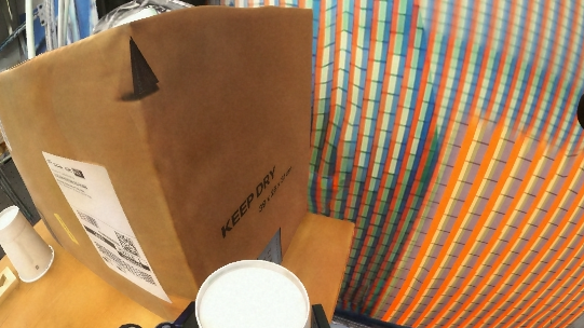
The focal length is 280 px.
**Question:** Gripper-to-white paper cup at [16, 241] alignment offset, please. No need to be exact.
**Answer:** 15 inches left, then 0 inches up

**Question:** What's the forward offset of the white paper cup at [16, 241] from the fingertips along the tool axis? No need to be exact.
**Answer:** 4 inches

